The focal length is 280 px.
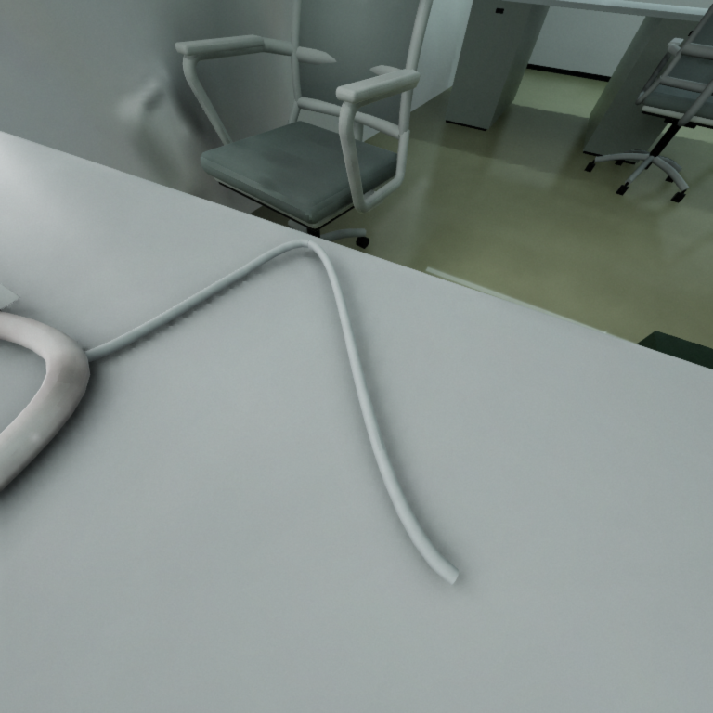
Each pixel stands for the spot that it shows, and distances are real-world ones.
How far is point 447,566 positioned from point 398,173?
1071mm

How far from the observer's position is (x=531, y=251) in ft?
4.75

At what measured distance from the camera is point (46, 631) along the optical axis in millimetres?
62

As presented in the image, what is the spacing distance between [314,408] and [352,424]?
1.4 centimetres

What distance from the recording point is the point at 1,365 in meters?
0.10

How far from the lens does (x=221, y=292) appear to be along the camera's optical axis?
126 mm

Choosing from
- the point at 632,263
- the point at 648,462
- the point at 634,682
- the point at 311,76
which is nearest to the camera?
the point at 634,682

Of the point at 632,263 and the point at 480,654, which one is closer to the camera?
the point at 480,654

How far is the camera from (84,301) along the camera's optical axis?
0.12 metres

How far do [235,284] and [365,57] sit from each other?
43.73 inches

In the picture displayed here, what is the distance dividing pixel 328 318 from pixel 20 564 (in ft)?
0.36

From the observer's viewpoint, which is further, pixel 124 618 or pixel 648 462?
pixel 648 462

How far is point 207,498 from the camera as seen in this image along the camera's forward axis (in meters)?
0.08

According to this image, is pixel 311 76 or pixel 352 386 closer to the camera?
pixel 352 386

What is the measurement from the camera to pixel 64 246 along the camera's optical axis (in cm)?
13.9

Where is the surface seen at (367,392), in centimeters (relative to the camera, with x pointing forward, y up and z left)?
(9.4, -1.2, -0.4)

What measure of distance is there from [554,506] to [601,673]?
1.31 inches

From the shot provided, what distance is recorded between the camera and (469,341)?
116mm

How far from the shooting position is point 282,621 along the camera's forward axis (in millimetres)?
65

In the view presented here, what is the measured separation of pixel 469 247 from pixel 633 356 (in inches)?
59.51

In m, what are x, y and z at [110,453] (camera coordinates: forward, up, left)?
(0.084, -0.029, 0.074)

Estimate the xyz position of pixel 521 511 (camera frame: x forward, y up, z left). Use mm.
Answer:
(80, -44, -47)

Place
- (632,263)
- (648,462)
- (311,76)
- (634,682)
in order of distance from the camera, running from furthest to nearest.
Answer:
(632,263)
(311,76)
(648,462)
(634,682)
